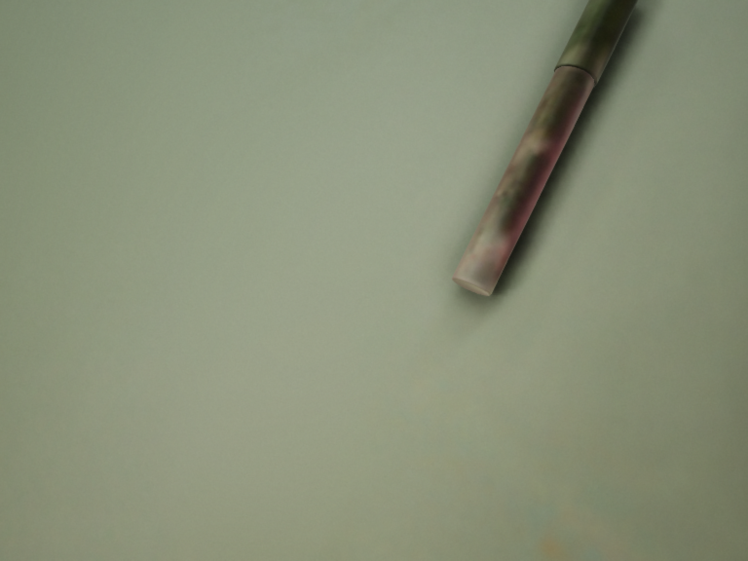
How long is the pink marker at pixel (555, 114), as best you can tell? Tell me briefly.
It's about 6.9 cm long.
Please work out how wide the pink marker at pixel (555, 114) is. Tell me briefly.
The pink marker at pixel (555, 114): about 1.2 cm.
